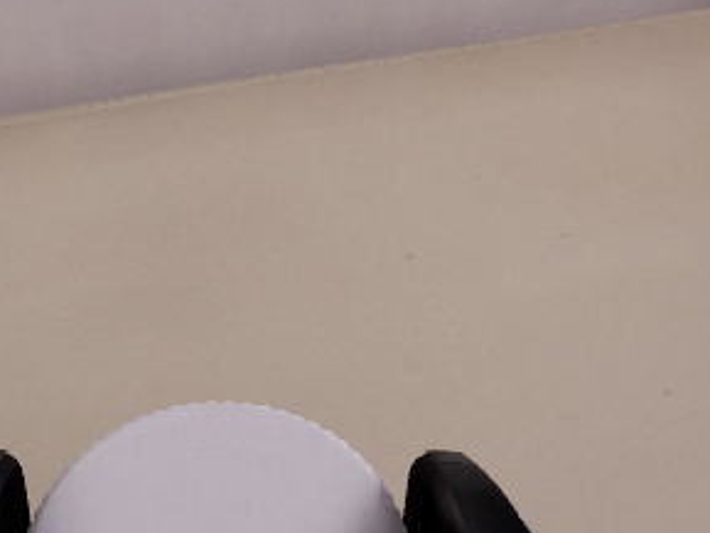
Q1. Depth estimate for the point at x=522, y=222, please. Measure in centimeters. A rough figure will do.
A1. 43 centimeters.

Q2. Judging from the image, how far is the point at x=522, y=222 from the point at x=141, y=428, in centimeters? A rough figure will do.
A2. 35 centimeters.

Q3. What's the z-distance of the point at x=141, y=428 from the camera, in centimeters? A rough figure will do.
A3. 10 centimeters.

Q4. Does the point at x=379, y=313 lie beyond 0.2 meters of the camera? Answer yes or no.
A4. Yes.

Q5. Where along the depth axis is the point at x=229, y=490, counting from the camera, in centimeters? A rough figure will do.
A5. 9 centimeters.

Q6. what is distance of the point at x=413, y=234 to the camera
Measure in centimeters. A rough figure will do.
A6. 42 centimeters.

